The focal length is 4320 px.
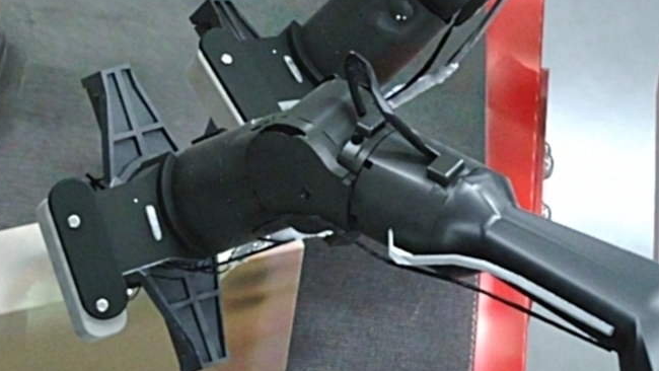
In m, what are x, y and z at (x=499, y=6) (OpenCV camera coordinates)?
(0.093, -0.098, 2.363)

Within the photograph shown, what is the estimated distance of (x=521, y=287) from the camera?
6.704 ft

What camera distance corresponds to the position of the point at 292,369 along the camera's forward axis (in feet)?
8.104

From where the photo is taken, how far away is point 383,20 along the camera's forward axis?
93.36 inches

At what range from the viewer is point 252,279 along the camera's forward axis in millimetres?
2348

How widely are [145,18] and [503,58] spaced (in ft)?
0.720

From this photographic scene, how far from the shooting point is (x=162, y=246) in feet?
7.163

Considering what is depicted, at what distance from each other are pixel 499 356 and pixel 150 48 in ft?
0.990

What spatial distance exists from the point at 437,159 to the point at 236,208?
0.128 m

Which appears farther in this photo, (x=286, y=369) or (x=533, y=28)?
(x=533, y=28)

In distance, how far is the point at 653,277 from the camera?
2033 millimetres

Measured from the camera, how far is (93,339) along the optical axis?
2168 mm

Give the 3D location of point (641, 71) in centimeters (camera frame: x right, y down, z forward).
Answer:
(26.7, -9.8, 370.8)

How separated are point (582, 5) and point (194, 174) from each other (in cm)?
161.1

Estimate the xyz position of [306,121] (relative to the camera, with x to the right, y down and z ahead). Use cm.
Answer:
(-1.1, -3.1, 210.6)

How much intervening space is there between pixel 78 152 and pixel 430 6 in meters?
0.288

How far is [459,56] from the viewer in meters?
2.411

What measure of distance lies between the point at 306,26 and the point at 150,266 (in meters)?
0.240

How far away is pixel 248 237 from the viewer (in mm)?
2177
